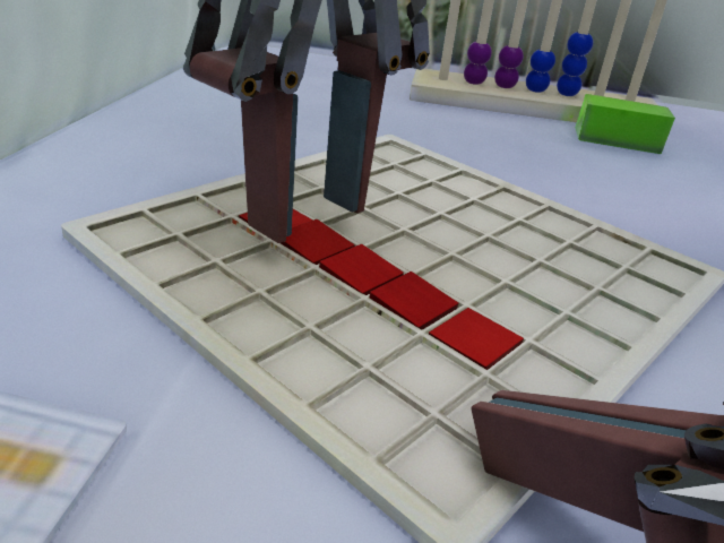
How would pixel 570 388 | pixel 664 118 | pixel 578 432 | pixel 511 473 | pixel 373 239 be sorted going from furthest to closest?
pixel 664 118
pixel 373 239
pixel 570 388
pixel 511 473
pixel 578 432

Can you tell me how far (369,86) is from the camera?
0.857 ft

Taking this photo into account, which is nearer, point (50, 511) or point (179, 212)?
point (50, 511)

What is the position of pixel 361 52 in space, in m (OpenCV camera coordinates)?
(0.000, -0.089, 0.259)

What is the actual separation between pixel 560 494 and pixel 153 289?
162 millimetres

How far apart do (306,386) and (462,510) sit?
64 mm

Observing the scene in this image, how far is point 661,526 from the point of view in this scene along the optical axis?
0.111m

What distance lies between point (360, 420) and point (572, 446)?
2.72 inches

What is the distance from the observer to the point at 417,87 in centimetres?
50.7

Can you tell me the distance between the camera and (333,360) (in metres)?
0.222

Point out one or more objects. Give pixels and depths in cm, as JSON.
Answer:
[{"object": "blue bead", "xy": [577, 42], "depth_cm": 49.5}, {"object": "green block", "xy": [651, 136], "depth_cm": 45.3}]

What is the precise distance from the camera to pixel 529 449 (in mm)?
165

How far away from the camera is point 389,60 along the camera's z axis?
0.835ft

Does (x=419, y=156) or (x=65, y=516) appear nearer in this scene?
(x=65, y=516)

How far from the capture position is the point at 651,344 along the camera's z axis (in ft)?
0.801

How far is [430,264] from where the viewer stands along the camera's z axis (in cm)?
28.0

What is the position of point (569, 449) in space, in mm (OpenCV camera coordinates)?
(50, 43, 153)

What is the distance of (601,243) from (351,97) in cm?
14.7
